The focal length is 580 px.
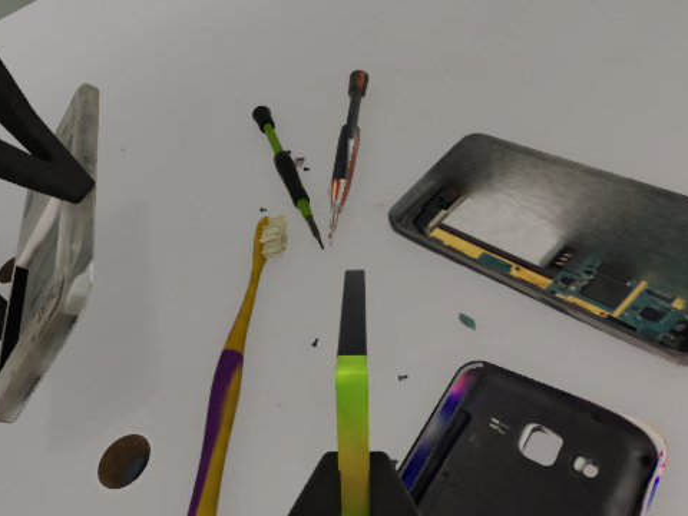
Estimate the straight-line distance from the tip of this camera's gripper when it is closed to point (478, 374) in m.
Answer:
0.121

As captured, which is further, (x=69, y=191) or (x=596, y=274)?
(x=596, y=274)

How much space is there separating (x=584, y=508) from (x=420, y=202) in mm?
156

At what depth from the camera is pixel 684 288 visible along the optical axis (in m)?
0.218

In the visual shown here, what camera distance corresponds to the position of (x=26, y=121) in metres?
0.202

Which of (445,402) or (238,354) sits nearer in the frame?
(445,402)

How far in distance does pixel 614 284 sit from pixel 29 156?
0.217 meters

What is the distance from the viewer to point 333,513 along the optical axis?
0.262ft

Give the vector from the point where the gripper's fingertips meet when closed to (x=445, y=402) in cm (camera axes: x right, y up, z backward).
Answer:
(3.5, -1.2, -10.6)

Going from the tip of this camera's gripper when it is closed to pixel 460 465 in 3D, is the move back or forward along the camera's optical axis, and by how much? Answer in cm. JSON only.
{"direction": "forward", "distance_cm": 9.2}

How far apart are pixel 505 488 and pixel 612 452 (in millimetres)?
36

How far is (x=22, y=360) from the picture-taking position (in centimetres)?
18.7

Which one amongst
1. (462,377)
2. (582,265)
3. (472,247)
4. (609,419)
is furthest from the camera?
(472,247)

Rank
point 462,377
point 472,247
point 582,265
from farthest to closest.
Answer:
point 472,247 > point 582,265 > point 462,377

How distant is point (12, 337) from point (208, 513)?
102 mm

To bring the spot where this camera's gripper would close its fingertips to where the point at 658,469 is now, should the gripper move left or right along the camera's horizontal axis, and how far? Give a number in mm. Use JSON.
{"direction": "right", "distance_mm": 94}

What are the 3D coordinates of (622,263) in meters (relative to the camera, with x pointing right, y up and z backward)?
(0.113, -0.002, -0.233)

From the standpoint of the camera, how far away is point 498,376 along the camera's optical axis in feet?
0.702

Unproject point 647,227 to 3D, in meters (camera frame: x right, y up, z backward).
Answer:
(0.127, 0.013, -0.242)

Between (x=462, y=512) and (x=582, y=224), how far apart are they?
13.4 cm

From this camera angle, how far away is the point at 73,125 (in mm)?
245

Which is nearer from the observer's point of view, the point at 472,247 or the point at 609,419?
the point at 609,419

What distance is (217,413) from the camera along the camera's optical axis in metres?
0.228

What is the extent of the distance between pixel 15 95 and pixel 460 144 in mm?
204

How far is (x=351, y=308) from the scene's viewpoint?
11.8 cm

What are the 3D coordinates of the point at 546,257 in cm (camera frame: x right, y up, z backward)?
(8.6, 0.0, -24.5)

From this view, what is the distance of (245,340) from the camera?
0.849ft
